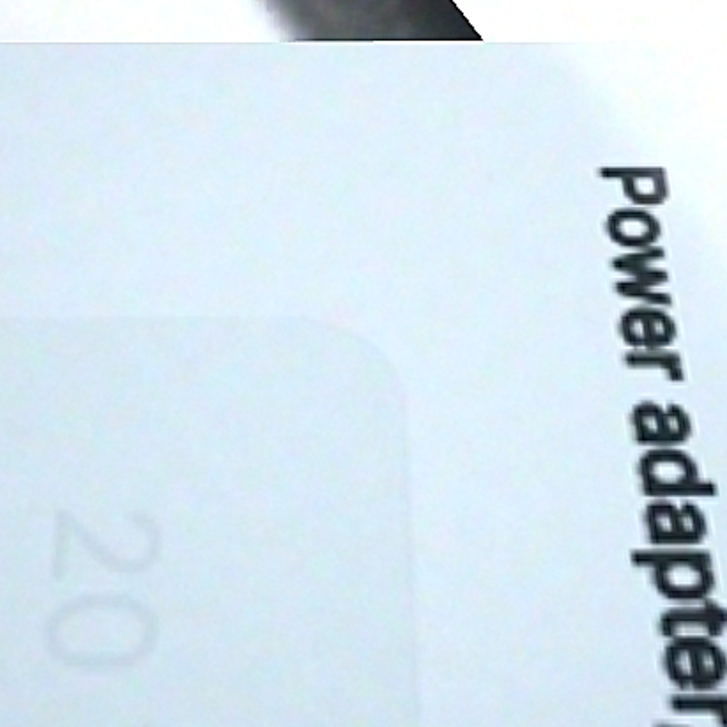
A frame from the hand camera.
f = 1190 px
Query: Not the pixel distance, the real one: how far is the point at (273, 512) from the point at (11, 680)? Give it in cm.
Result: 1.9 centimetres.
Query: I'd like to know the distance between the point at (301, 646) and the point at (621, 198). Give it in cm.
Result: 3.9 centimetres.
Query: Using depth, how far is the point at (207, 359) from the point at (545, 347)? Give it in cm.
Result: 2.3 centimetres.
Query: The point at (273, 512) — depth? Give it in cm.
Result: 7.5 centimetres.
Query: Farther one, the point at (278, 85) or the point at (11, 680)?
Result: The point at (278, 85).
